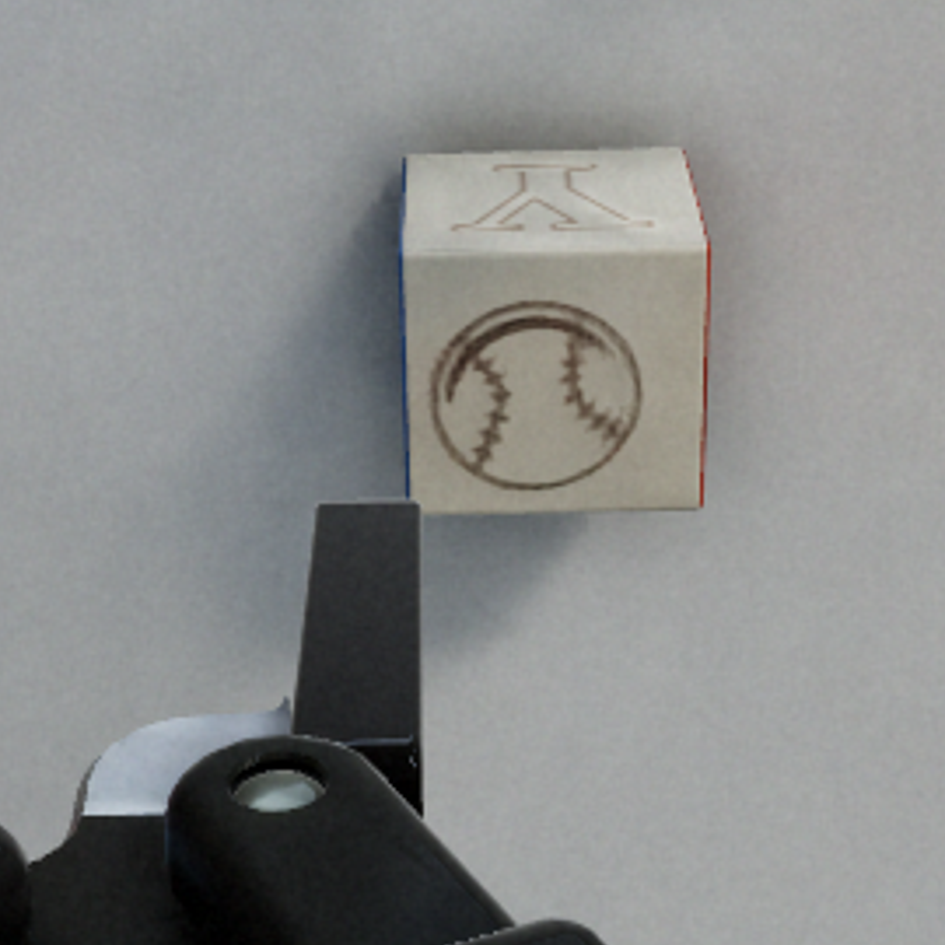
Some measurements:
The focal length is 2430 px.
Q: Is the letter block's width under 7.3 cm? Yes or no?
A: Yes.
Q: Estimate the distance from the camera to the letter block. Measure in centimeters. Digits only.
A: 23.9
